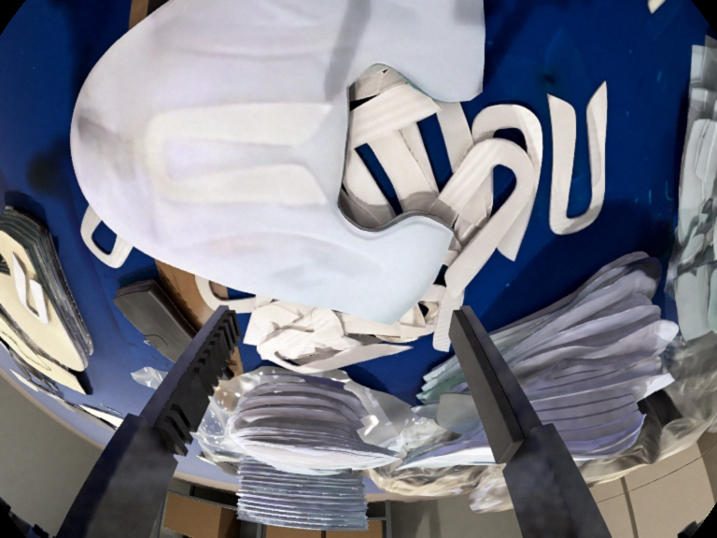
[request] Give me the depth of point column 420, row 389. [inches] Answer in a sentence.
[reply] Looking through the camera, point column 420, row 389 is about 15.8 inches away.
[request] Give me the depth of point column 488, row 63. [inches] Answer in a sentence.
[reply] Looking through the camera, point column 488, row 63 is about 5.6 inches away.
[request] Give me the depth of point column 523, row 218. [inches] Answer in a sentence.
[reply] Looking through the camera, point column 523, row 218 is about 8.4 inches away.
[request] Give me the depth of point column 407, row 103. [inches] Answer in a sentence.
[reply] Looking through the camera, point column 407, row 103 is about 6.2 inches away.
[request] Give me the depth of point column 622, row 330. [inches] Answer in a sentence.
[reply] Looking through the camera, point column 622, row 330 is about 8.3 inches away.
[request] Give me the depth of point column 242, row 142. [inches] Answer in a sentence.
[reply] Looking through the camera, point column 242, row 142 is about 6.2 inches away.
